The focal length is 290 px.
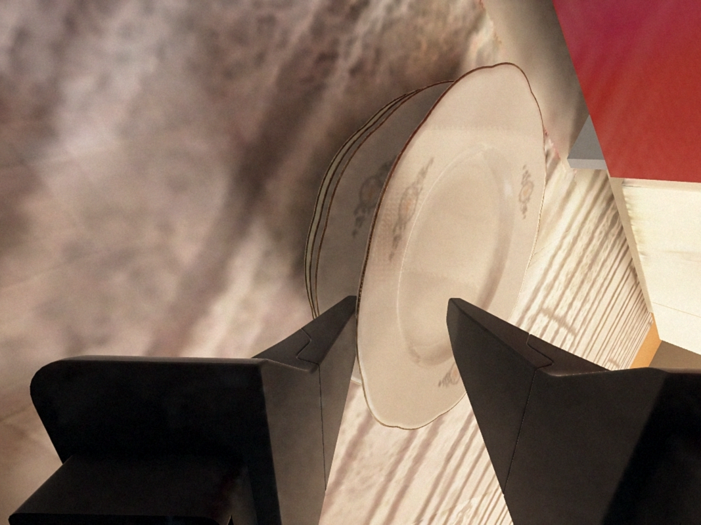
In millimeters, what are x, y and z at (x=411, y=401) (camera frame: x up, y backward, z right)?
(-68, -141, 32)

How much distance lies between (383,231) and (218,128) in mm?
85

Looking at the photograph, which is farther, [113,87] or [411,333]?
[411,333]

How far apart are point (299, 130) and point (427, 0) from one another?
10.1cm

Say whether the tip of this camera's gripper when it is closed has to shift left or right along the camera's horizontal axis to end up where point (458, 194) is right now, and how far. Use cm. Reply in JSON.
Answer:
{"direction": "right", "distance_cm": 3.4}

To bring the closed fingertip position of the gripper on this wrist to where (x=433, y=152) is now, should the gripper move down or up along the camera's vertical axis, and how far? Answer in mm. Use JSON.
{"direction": "up", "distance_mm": 58}

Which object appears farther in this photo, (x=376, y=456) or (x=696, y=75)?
(x=376, y=456)

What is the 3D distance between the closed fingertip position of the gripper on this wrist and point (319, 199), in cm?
6.0

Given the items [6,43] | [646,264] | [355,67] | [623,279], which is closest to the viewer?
[6,43]

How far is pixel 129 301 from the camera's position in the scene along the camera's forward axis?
0.128 metres

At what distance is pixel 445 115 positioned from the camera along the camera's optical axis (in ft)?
0.318

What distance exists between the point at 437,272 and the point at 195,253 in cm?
11.4

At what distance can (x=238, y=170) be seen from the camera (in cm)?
13.2

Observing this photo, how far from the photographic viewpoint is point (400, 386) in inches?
5.16

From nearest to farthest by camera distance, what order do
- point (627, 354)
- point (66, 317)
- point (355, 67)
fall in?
point (66, 317) → point (355, 67) → point (627, 354)

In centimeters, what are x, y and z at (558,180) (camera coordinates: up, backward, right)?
(8.4, -27.8, 21.5)

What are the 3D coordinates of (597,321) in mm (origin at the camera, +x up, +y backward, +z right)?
(-114, -516, 481)

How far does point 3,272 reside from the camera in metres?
0.108

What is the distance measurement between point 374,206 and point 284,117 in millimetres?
57

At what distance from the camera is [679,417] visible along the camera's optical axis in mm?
32

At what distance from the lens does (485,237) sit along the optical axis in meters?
0.177

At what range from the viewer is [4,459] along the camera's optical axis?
4.91 inches

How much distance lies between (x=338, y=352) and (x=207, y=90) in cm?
11.3

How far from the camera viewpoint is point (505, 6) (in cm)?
17.7

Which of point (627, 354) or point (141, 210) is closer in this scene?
point (141, 210)

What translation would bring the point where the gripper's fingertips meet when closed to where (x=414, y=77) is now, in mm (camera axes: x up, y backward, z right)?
(123, -52, 17)

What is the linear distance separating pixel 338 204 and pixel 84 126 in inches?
3.41
